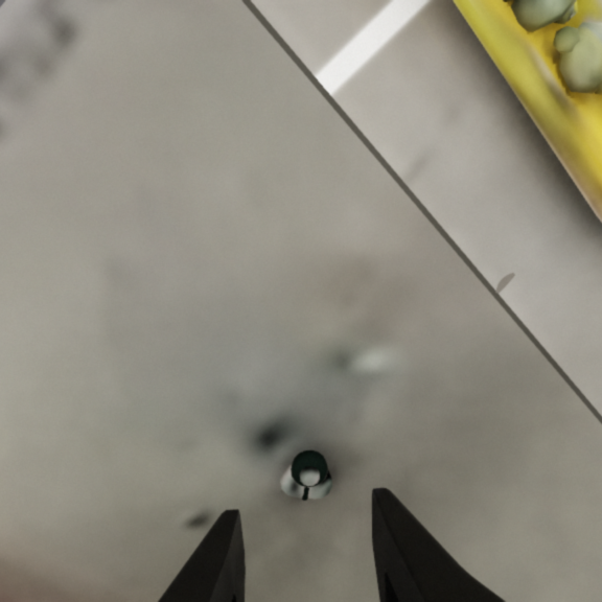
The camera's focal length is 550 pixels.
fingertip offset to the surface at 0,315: left: 5.7cm / up: 4.1cm / forward: 1.2cm
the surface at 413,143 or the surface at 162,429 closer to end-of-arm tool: the surface at 162,429
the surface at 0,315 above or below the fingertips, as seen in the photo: above
